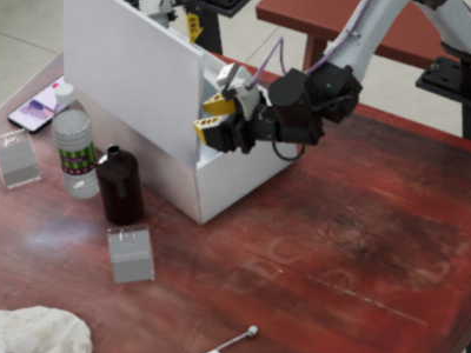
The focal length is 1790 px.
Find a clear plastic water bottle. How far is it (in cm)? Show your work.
Position in the image: (77, 179)
Endpoints: (59, 153), (94, 146)
Size in the image = sqrt((94 - 59)^2 + (153 - 146)^2) = 36 px
True size ≈ 6.0 cm
Distance = focal length * true size / size in the image = 1790 * 6.0 / 36 = 298.3 cm
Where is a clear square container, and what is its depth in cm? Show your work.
Position in the image: (121, 240)
Endpoints: (126, 226), (134, 282)
Size in the image = sqrt((134 - 126)^2 + (282 - 226)^2) = 57 px
True size ≈ 9.6 cm
Distance = focal length * true size / size in the image = 1790 * 9.6 / 57 = 301.5 cm
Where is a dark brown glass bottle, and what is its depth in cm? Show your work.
Position in the image: (115, 208)
Endpoints: (99, 189), (141, 180)
Size in the image = sqrt((141 - 99)^2 + (189 - 180)^2) = 43 px
True size ≈ 7.2 cm
Distance = focal length * true size / size in the image = 1790 * 7.2 / 43 = 299.7 cm
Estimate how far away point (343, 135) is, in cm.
315.0
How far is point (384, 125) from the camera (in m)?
3.16
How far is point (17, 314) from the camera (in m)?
2.90
